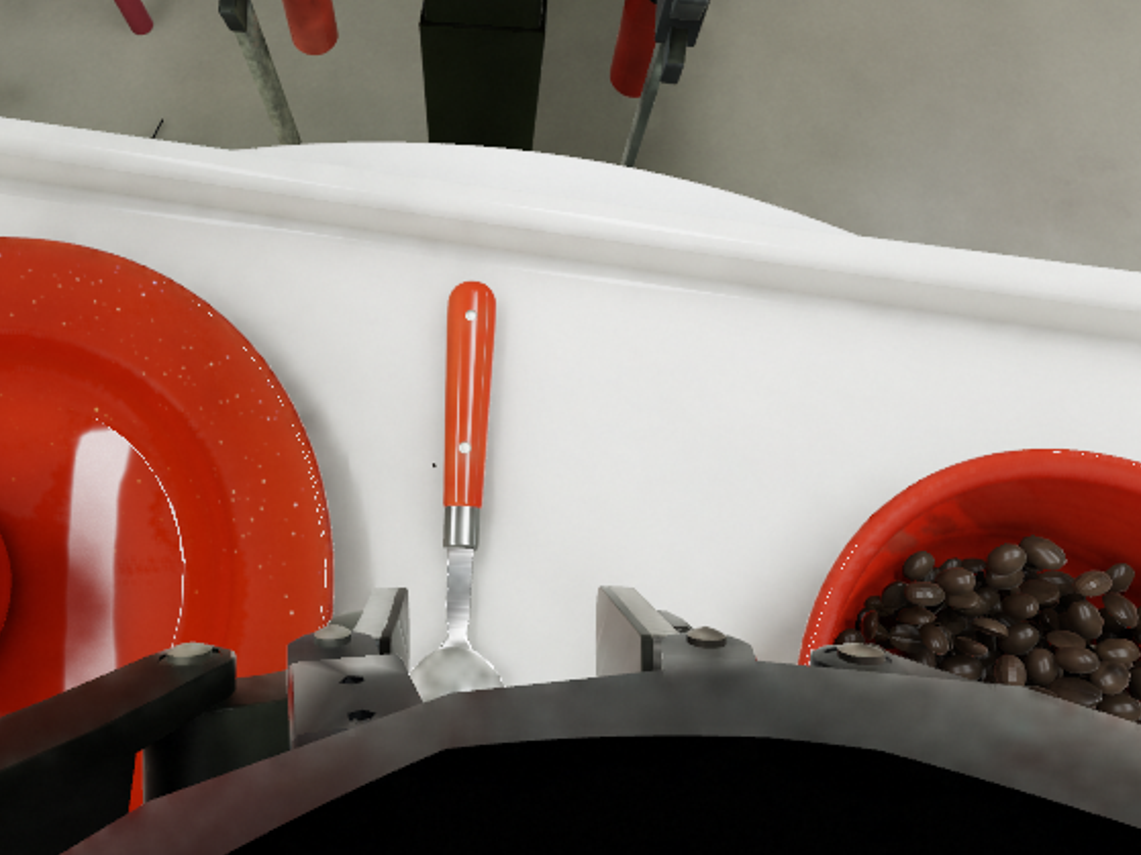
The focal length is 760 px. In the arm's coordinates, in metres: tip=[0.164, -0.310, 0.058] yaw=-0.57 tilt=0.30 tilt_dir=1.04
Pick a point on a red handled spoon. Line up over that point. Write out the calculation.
Red handled spoon: at (462, 390)
Where the gripper would land: (488, 642)
Offset right in the image: about -0.008 m
Offset up in the image: about 0.085 m
Image right, in the arm's axes = (cos(yaw), sin(yaw)) = (cos(-0.57), sin(-0.57)) = (0.842, -0.540)
Image up, in the arm's axes = (-sin(yaw), cos(yaw)) = (0.540, 0.842)
Move = offset right * image right + offset up * image up = -0.008 * (0.842, -0.540) + 0.085 * (0.540, 0.842) = (0.039, 0.076) m
New position = tip + move = (0.164, -0.310) + (0.039, 0.076) = (0.203, -0.234) m
Distance to move = sqrt(0.039^2 + 0.076^2) = 0.085 m
Lined up already (within 0.02 m)? 0.085 >= 0.02, so no
